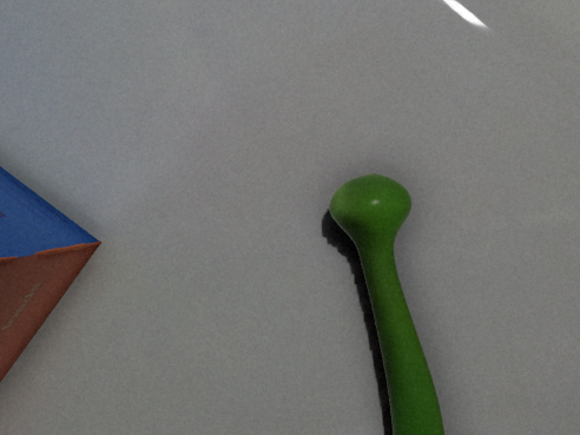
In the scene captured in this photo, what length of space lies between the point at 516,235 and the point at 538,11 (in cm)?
5.8

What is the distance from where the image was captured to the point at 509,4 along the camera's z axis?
0.199m

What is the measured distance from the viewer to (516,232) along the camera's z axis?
199 millimetres

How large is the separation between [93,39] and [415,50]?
8.2 centimetres

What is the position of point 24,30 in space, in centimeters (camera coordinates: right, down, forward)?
(-6.7, -4.8, 21.1)

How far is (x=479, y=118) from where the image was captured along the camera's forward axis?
199 millimetres

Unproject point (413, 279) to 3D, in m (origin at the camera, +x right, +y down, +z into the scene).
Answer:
(0.032, 0.016, 0.202)

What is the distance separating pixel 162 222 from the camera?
0.209 meters

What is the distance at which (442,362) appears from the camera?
20.2 cm

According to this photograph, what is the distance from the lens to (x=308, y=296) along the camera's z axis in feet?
0.673

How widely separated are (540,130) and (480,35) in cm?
2.9

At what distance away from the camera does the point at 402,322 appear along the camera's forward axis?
18.9 centimetres

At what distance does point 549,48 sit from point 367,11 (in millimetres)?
48

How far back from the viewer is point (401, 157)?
202 mm

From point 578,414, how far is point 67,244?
13.3cm

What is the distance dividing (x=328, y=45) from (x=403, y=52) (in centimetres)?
1.9

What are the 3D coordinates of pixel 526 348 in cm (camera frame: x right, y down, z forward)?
(6.1, 3.4, 19.9)

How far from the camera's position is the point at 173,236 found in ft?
0.683
